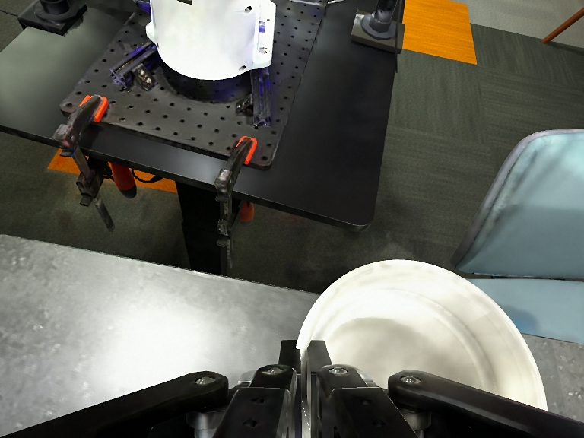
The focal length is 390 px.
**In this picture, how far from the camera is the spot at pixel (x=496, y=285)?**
Approximately 79.0 centimetres.

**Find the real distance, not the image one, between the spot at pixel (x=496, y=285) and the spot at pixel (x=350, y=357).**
Best guess: 66.1 centimetres.

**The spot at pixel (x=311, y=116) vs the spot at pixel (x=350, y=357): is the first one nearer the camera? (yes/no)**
no

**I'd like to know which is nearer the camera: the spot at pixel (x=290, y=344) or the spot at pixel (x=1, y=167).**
The spot at pixel (x=290, y=344) sits closer.

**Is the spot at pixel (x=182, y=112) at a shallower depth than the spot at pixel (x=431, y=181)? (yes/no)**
yes

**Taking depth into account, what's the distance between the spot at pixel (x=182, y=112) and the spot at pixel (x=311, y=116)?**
About 19.3 centimetres apart.

